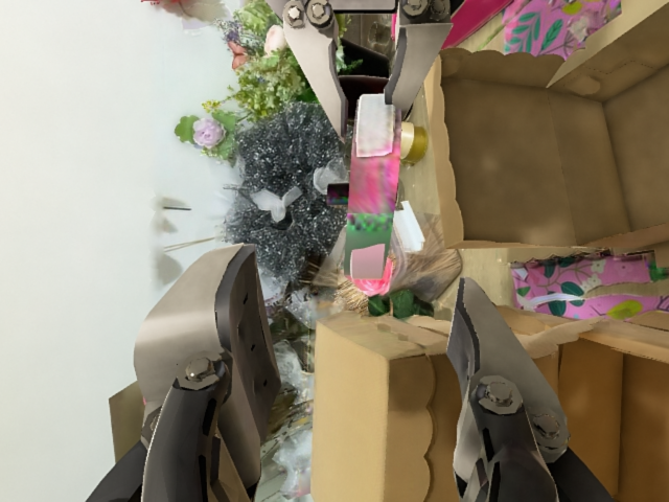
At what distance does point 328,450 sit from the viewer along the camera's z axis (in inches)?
11.15

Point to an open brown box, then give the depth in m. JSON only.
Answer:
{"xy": [592, 159], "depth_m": 0.339}

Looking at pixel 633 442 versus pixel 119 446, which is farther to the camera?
pixel 119 446

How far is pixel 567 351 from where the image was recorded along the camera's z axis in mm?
273

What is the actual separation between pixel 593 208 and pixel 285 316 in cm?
48.7

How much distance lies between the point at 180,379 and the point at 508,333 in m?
0.08

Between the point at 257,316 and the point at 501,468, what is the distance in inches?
2.77

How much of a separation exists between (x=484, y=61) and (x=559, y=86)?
8.4 centimetres

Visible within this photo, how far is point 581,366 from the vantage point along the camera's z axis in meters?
0.28

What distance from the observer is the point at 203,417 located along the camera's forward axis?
7.1cm

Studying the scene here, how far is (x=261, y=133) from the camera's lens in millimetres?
668

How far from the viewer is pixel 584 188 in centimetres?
32.6

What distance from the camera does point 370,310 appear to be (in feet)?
1.88

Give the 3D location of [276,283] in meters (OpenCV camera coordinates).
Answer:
(-0.101, 0.058, 0.708)

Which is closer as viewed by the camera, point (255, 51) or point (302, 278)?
point (302, 278)

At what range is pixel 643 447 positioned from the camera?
0.916 feet

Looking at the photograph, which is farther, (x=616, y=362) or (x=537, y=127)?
(x=537, y=127)

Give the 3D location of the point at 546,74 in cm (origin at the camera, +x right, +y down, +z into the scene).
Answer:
(17.7, -14.7, 32.5)
